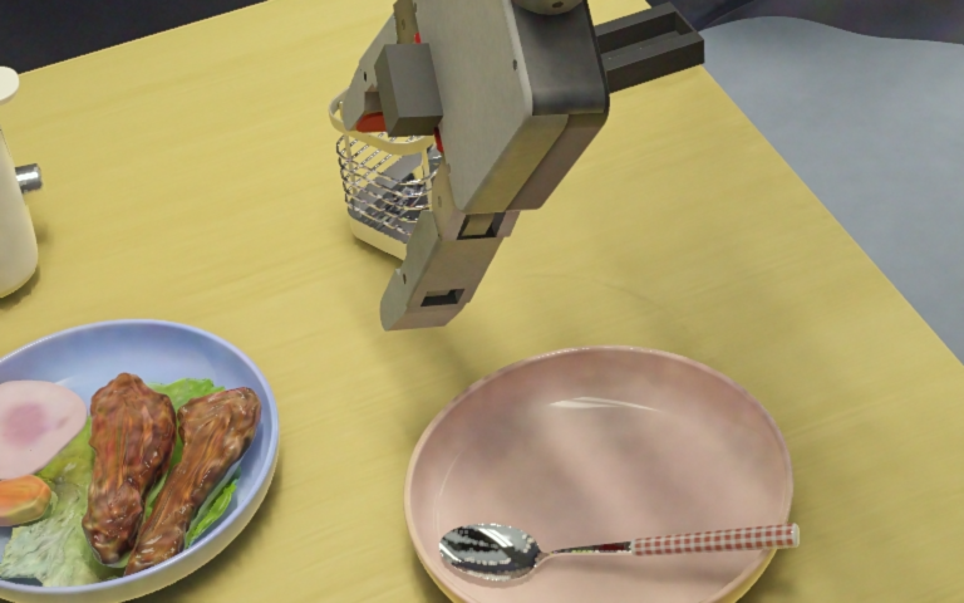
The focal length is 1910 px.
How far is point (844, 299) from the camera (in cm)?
115.8
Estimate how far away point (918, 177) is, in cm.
236.3
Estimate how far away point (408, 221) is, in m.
1.189
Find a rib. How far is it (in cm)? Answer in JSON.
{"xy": [219, 444], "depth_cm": 107.1}
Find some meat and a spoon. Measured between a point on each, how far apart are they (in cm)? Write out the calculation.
Meat: at (123, 489), depth ≈ 104.6 cm
Spoon: at (502, 549), depth ≈ 103.1 cm
Difference in the image plane ≈ 21.0 cm
Depth difference = 104.6 - 103.1 = 1.5 cm
Straight-line distance = √(difference in the image plane² + depth difference²) = √(21.0² + 1.5²) = 21.1 cm
